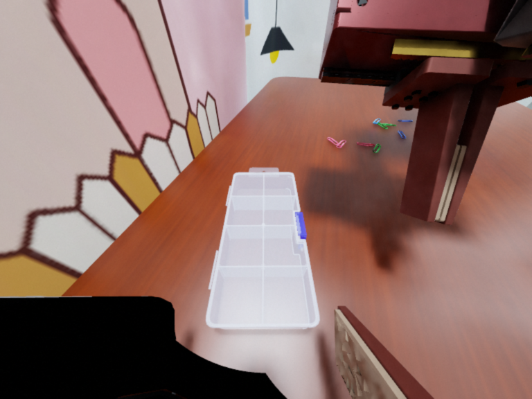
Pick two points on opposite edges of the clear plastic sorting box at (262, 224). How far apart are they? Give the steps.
Actual size: about 13.9 cm
Opposite edges: (262, 167), (262, 329)
Size in the image = 329 - 167 = 162 px
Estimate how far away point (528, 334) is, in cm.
11.1
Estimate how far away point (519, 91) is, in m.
0.081
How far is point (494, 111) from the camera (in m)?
0.080
